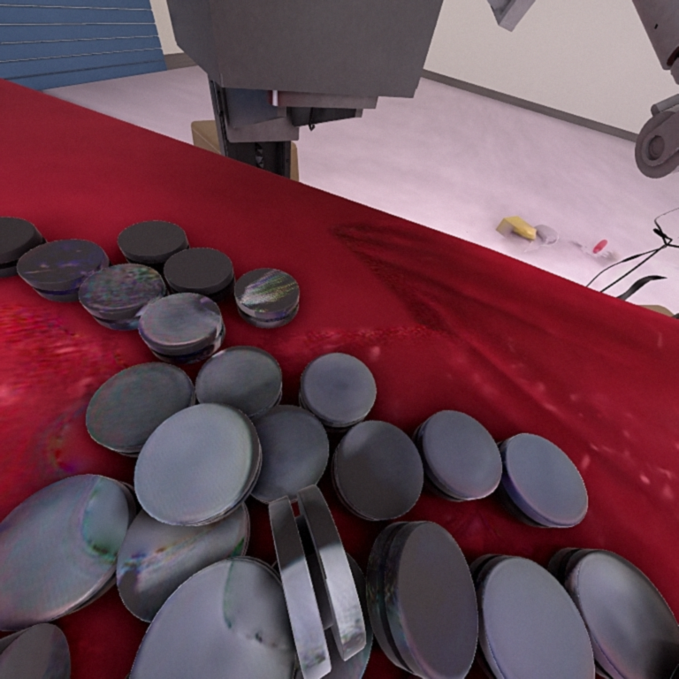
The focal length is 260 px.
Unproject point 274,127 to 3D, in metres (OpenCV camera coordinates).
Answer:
(-0.123, -0.400, 0.496)

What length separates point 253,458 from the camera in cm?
7.9

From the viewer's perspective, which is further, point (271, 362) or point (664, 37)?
point (664, 37)

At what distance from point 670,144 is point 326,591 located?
482 mm

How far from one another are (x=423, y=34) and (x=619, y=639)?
519mm

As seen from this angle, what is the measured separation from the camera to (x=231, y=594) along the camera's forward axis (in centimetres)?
6.1

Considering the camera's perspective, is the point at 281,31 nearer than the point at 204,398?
No

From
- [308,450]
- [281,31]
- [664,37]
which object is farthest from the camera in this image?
[664,37]

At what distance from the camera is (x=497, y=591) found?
8.0cm

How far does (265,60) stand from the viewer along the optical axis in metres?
0.260

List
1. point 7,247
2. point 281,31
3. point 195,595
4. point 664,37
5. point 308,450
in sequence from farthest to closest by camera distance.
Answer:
point 664,37 > point 281,31 > point 7,247 > point 308,450 > point 195,595

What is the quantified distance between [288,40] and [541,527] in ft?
1.380

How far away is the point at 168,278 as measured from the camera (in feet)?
0.429

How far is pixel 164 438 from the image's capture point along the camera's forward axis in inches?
3.06

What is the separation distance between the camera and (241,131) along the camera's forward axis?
472 millimetres

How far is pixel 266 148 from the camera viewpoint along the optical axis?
1.888 ft

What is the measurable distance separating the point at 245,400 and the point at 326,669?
0.073 m

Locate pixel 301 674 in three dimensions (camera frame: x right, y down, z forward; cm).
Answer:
(-0.9, 8.2, 6.5)

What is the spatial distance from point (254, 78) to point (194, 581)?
38.4cm

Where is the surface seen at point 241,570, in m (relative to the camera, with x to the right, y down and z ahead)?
(-0.024, 0.056, 0.064)

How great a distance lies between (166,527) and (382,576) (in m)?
0.064

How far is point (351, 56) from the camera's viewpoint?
0.971ft

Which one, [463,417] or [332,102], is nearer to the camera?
[463,417]
